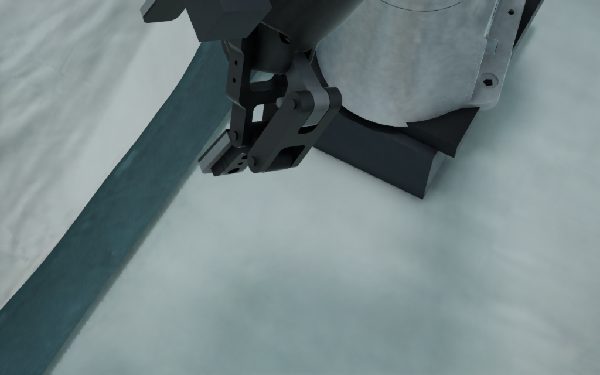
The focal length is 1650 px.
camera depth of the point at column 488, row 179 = 4.8 ft
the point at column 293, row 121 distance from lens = 2.6 ft
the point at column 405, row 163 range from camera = 4.6 ft
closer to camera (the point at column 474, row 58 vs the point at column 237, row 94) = the point at column 237, row 94
